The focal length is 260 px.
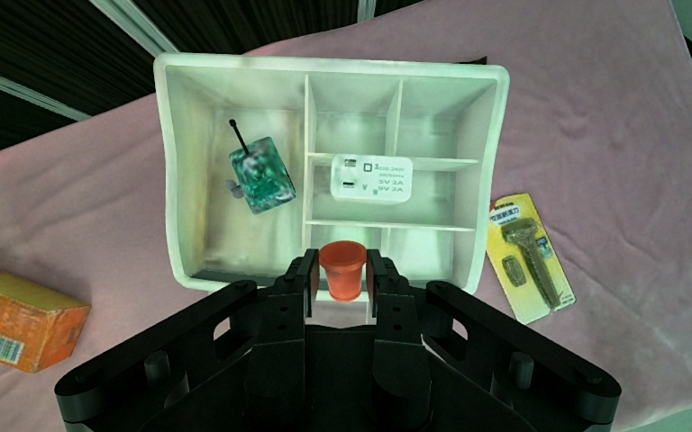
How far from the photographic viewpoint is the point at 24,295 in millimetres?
365

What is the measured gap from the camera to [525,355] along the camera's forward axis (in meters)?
0.070

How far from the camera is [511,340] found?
0.247 feet

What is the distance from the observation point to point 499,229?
0.395m

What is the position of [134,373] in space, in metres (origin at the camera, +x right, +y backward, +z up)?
(-0.054, -0.067, -0.040)

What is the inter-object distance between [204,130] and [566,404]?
0.238m

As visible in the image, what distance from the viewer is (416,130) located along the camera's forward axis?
0.208 m

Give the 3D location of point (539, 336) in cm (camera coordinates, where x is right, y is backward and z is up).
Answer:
(5.7, -7.7, -3.5)

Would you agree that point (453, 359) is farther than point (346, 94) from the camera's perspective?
No

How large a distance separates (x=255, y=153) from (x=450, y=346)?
0.525ft

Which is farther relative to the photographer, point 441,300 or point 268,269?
point 268,269

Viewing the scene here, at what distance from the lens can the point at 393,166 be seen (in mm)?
158

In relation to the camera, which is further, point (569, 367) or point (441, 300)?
point (441, 300)

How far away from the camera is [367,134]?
208 millimetres

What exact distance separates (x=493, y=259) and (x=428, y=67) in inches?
13.14

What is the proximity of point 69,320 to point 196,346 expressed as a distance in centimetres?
46.9

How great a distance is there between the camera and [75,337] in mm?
392
